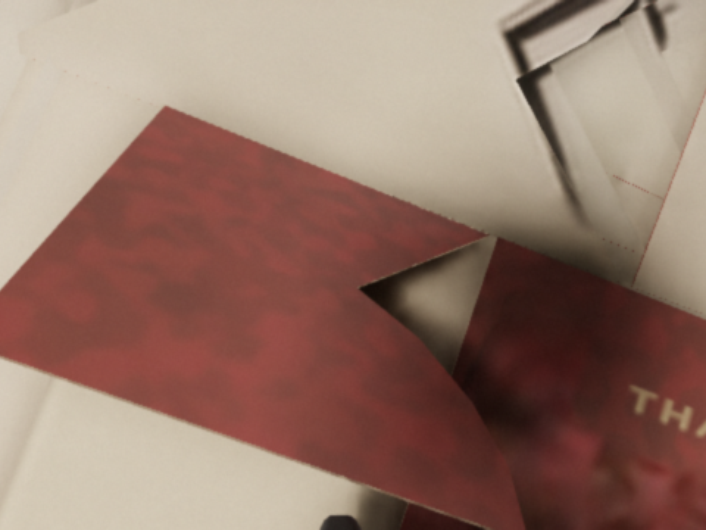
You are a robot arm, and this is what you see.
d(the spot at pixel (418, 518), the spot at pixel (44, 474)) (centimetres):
6.9
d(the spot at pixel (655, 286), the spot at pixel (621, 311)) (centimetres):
1.3
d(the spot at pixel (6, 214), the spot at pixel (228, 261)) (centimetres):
5.7
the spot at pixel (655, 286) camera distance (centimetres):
14.4
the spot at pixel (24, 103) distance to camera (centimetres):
12.5
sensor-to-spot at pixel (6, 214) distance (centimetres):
12.4
